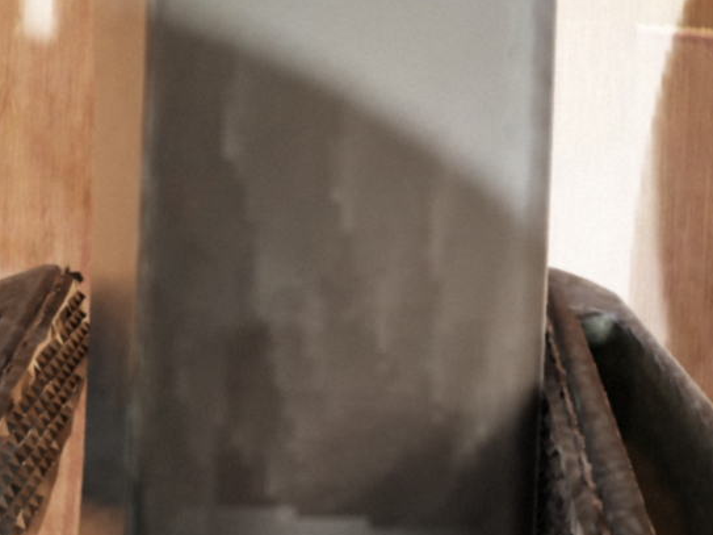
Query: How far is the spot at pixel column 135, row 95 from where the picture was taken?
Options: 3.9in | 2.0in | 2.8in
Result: 2.8in
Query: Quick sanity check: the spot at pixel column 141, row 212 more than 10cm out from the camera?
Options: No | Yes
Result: No
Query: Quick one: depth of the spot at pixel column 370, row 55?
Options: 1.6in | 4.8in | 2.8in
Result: 2.8in
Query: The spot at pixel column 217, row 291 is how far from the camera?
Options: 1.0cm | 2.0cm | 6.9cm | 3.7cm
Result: 6.9cm
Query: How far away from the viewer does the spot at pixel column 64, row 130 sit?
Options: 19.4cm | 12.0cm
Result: 19.4cm
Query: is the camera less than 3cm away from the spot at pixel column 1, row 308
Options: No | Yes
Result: No
